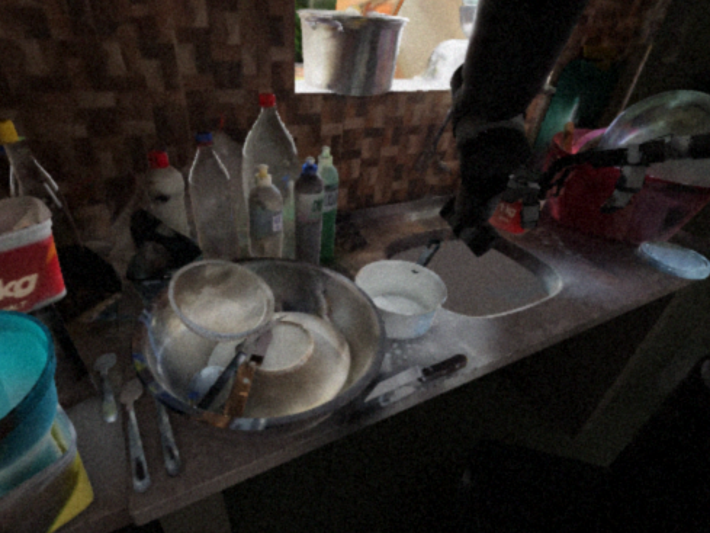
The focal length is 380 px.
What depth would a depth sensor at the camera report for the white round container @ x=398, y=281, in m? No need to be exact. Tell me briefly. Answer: In this image, the depth of the white round container @ x=398, y=281 is roughly 0.79m.
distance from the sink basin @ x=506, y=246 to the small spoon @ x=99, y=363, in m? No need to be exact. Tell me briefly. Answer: As the crow flies, the sink basin @ x=506, y=246 to the small spoon @ x=99, y=363 is 0.97m.
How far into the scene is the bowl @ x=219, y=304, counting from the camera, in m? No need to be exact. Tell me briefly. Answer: Measured from the camera, the bowl @ x=219, y=304 is 0.63m away.
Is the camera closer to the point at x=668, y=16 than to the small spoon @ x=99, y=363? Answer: no
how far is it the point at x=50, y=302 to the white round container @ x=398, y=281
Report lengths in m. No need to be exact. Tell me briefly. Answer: distance from the point at x=50, y=302 to the white round container @ x=398, y=281 is roughly 0.58m
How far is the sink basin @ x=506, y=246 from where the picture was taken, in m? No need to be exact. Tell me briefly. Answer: The depth of the sink basin @ x=506, y=246 is 1.06m.
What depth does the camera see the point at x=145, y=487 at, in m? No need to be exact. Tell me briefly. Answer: Seen from the camera, the point at x=145, y=487 lies at a depth of 0.44m.
